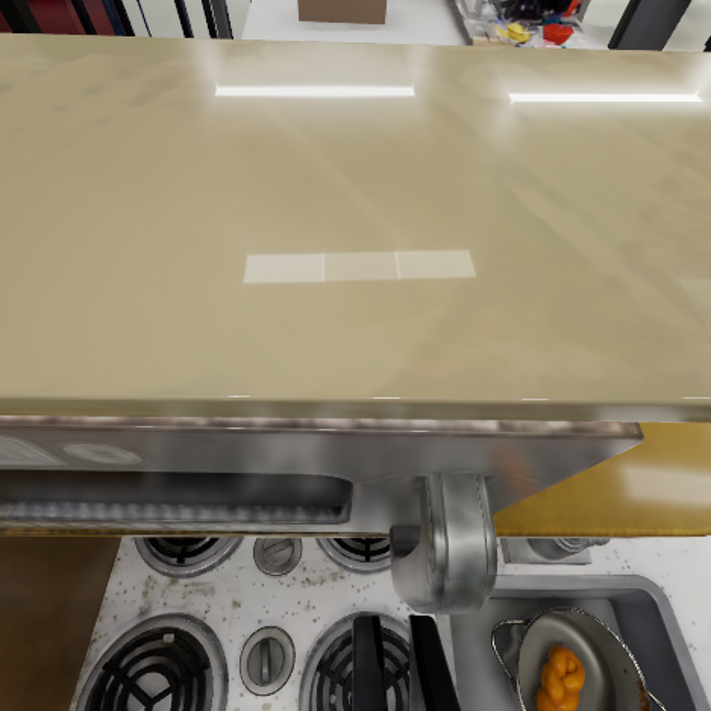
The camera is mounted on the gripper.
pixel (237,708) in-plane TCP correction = Left 11.9 cm, down 26.1 cm
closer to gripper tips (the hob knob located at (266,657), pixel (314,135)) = Pixel (314,135)
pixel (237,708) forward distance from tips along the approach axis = 24.9 cm
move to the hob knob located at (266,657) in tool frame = Left 9.3 cm, down 21.6 cm, forward 25.4 cm
